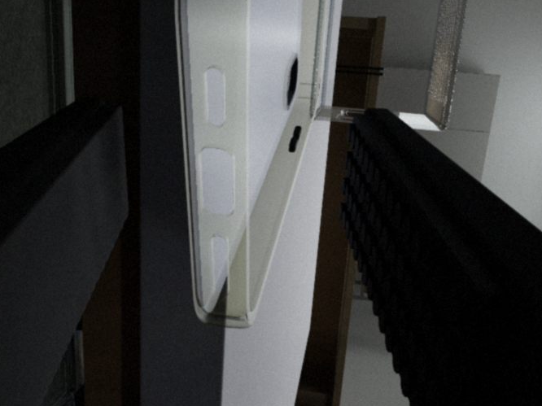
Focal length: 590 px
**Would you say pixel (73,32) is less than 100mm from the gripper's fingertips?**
yes

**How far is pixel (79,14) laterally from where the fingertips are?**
36mm to the left.

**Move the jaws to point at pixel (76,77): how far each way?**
Move 38mm to the left and 8mm up to align with pixel (76,77).

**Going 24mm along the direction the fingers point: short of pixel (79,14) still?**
yes

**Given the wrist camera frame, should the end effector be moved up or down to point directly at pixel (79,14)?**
Direction: up.

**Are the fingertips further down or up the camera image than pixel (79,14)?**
In the camera image, the fingertips appear further down.

